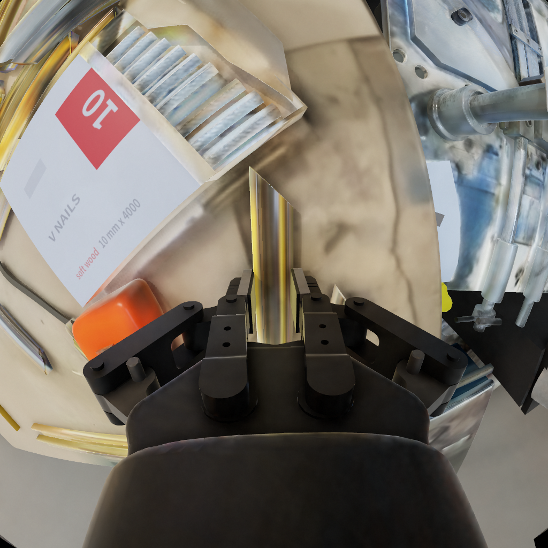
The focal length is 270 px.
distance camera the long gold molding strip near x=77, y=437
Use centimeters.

The long gold molding strip near x=77, y=437 sits about 25.3 cm away.

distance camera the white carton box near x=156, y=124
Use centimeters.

The white carton box near x=156, y=124 sits about 10.9 cm away.

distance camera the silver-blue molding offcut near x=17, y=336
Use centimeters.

The silver-blue molding offcut near x=17, y=336 sits about 19.1 cm away.

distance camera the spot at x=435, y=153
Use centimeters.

The spot at x=435, y=153 sits about 17.3 cm away.

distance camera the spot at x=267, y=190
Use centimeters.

The spot at x=267, y=190 sits about 13.6 cm away.

